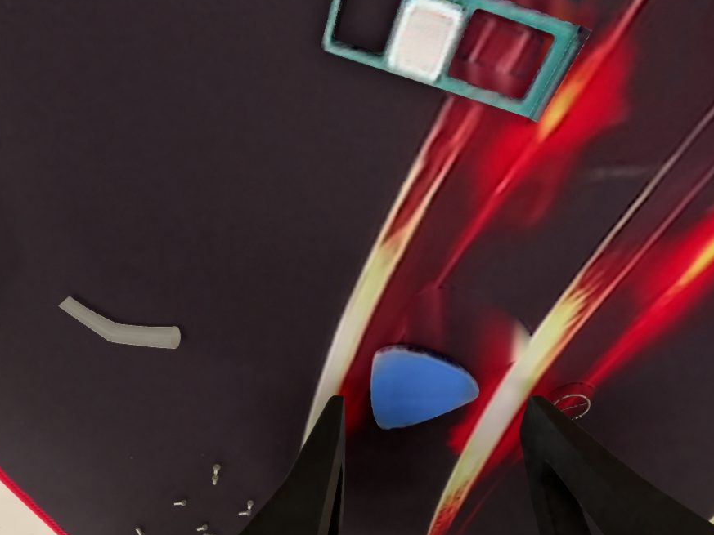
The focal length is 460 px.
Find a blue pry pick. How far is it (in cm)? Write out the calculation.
Position in the image: (417, 380)
Edge pixels: (371, 395), (460, 365)
Size in pixels = √((460 - 371)² + (395 - 365)²) = 94 px
True size ≈ 2.5 cm
Depth = focal length · true size / size in pixels = 460 · 2.5 / 94 = 12.2 cm
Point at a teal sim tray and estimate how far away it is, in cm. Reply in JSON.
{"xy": [422, 28], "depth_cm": 7.2}
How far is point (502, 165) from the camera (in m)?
0.087
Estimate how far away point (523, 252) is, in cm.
9.8
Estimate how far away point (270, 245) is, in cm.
9.7
